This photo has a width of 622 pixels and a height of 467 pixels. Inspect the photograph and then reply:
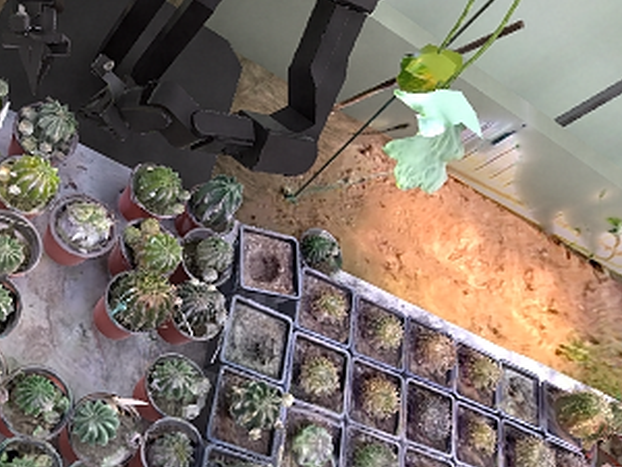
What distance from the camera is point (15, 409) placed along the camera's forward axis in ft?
3.622

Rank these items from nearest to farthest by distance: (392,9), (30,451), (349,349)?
(30,451)
(349,349)
(392,9)

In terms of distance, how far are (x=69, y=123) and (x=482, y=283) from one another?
189.5 centimetres

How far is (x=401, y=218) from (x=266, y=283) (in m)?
1.242

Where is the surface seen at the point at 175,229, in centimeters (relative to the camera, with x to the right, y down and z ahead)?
(-27.6, -0.8, 151.0)

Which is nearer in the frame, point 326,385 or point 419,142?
point 326,385

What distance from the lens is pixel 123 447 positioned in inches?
46.25

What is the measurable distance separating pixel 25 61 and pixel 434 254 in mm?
1757

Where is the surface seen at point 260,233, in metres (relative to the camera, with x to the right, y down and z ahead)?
(-0.102, 0.000, 1.499)

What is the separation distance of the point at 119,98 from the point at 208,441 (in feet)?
1.979

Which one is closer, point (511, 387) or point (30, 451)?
point (30, 451)

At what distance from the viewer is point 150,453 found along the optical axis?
121.6 centimetres

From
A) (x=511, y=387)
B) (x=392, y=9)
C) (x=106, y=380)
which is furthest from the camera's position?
(x=392, y=9)

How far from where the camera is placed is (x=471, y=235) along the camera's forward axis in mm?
2832

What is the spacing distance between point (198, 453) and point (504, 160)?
6.209 feet

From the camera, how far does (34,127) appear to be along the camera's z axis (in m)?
1.292

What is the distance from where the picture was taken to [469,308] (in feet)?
9.001

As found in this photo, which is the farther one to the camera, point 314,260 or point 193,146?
point 314,260

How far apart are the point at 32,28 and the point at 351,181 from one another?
4.787 ft

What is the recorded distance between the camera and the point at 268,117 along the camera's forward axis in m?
1.447

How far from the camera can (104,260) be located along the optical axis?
1.385 metres

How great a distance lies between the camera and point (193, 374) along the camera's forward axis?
129.9 centimetres

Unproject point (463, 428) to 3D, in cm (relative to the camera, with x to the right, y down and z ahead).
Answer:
(32.8, 42.2, 162.8)
